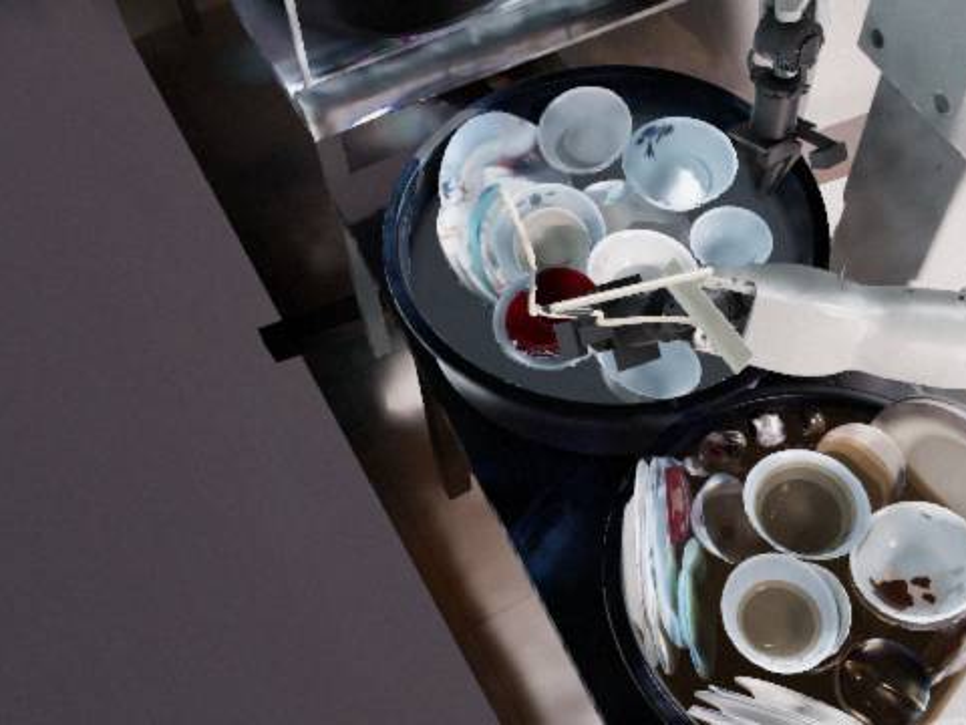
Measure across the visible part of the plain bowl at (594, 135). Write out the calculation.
True size ≈ 13.5 cm
Edge pixels: (537, 129), (631, 129)
Apparent size = 631 - 537 = 94 px
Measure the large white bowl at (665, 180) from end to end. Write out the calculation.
True size ≈ 15.8 cm
Edge pixels: (621, 164), (736, 164)
Apparent size = 736 - 621 = 115 px
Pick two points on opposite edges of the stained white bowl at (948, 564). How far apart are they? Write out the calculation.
True size ≈ 14.4 cm
Edge pixels: (889, 615), (949, 511)
Apparent size = √((949 - 889)² + (615 - 511)²) = 120 px
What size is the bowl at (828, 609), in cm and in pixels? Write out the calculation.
True size ≈ 13.8 cm
Edge pixels: (734, 568), (824, 658)
Apparent size = √((824 - 734)² + (658 - 568)²) = 127 px
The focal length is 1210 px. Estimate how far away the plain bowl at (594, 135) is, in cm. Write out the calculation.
Distance from the camera = focal length · true size / apparent size = 1210 · 13.5 / 94 = 173.8 cm
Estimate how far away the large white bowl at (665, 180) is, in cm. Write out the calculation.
Distance from the camera = focal length · true size / apparent size = 1210 · 15.8 / 115 = 166.2 cm
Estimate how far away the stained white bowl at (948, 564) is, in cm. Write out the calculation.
Distance from the camera = focal length · true size / apparent size = 1210 · 14.4 / 120 = 145.2 cm
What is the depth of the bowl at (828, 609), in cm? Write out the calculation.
Distance from the camera = focal length · true size / apparent size = 1210 · 13.8 / 127 = 131.5 cm
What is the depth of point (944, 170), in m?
1.546
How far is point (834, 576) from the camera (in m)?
1.373
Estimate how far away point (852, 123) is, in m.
2.718
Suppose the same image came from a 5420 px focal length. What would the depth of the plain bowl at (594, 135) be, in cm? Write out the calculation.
Distance from the camera = focal length · true size / apparent size = 5420 · 13.5 / 94 = 778.4 cm
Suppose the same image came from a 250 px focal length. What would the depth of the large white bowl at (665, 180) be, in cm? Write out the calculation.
Distance from the camera = focal length · true size / apparent size = 250 · 15.8 / 115 = 34.3 cm
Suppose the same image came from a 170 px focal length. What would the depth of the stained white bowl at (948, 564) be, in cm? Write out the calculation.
Distance from the camera = focal length · true size / apparent size = 170 · 14.4 / 120 = 20.4 cm
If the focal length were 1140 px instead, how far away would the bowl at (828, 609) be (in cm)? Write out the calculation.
Distance from the camera = focal length · true size / apparent size = 1140 · 13.8 / 127 = 123.9 cm
